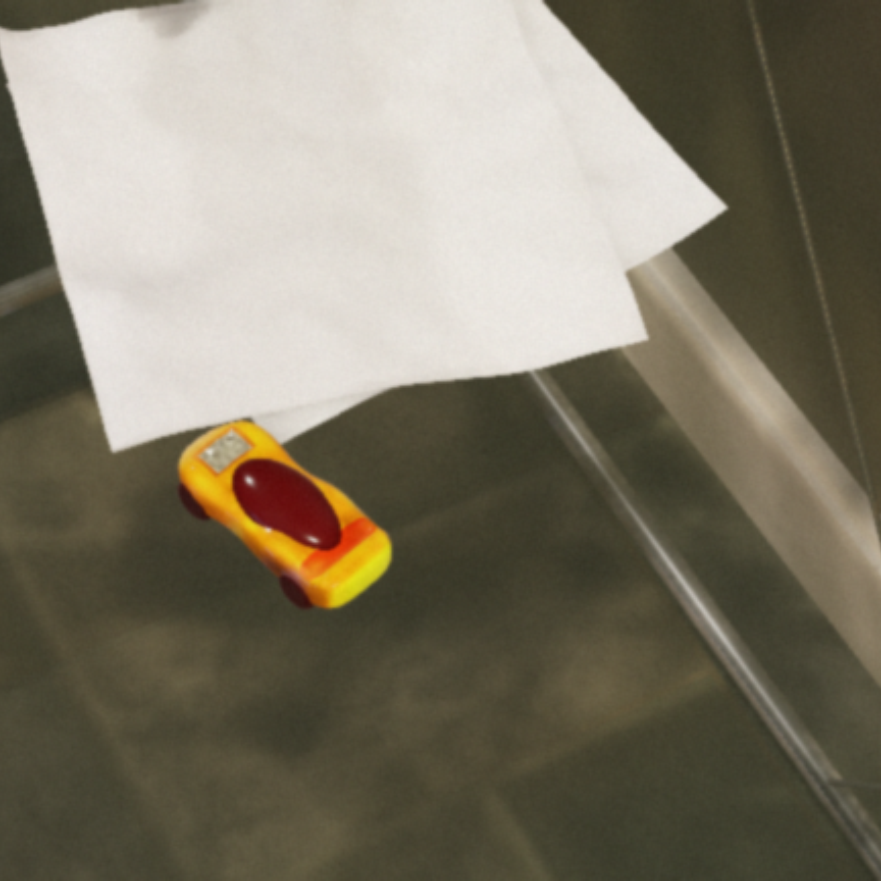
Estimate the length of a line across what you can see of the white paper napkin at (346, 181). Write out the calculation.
True size ≈ 16.4 cm
Edges: (51, 240), (566, 139)
Size in the image = √((566 − 51)² + (240 − 139)²) = 525 px
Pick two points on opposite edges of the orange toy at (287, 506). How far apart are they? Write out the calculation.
True size ≈ 2.8 cm
Edges: (251, 548), (314, 477)
Size in the image = √((314 − 251)² + (548 − 477)²) = 95 px
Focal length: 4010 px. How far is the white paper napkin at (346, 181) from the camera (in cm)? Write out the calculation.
Distance from the camera = focal length × true size ÷ size in the image = 4010 × 16.4 ÷ 525 = 125.3 cm
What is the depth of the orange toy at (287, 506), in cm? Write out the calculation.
Distance from the camera = focal length × true size ÷ size in the image = 4010 × 2.8 ÷ 95 = 118.2 cm
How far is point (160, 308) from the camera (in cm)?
121.1
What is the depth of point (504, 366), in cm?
120.7
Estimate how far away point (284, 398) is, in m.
1.192
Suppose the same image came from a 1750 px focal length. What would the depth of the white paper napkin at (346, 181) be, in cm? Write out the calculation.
Distance from the camera = focal length × true size ÷ size in the image = 1750 × 16.4 ÷ 525 = 54.7 cm
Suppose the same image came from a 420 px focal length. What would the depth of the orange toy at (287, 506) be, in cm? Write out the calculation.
Distance from the camera = focal length × true size ÷ size in the image = 420 × 2.8 ÷ 95 = 12.4 cm
